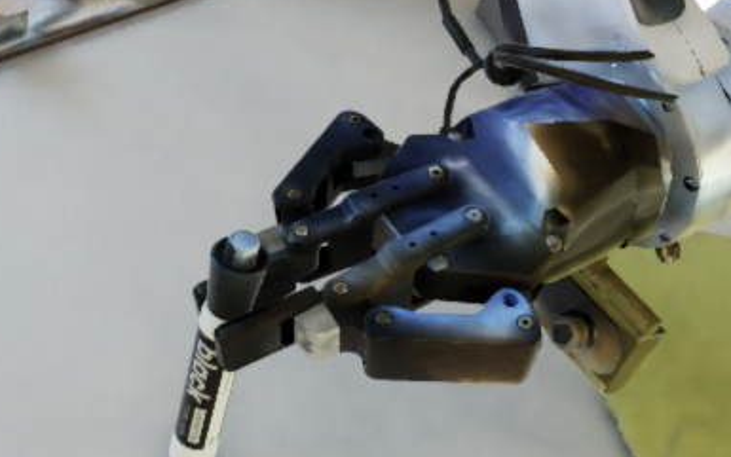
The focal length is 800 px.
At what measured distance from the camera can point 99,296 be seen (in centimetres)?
38.9

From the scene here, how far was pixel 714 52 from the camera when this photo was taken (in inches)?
11.97

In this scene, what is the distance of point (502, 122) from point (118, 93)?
1.021ft

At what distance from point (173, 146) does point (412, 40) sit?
289 mm

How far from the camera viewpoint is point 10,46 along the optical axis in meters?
0.508

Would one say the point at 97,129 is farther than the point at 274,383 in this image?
Yes

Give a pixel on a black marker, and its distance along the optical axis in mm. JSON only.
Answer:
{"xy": [213, 385], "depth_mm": 284}

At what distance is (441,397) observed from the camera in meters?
0.407

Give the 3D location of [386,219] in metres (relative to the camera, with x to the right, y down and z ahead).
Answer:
(0.008, -0.004, 0.295)

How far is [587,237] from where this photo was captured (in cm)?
29.4

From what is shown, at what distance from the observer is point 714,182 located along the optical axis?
0.303 metres

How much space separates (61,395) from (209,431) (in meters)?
0.084

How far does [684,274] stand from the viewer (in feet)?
1.785

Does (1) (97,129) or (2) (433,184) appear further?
(1) (97,129)

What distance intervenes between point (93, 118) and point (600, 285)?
32.0 centimetres

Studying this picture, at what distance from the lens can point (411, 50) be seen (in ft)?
2.262

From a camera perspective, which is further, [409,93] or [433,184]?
[409,93]

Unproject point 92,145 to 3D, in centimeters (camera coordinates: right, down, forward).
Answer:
(-16.5, -5.0, 47.3)
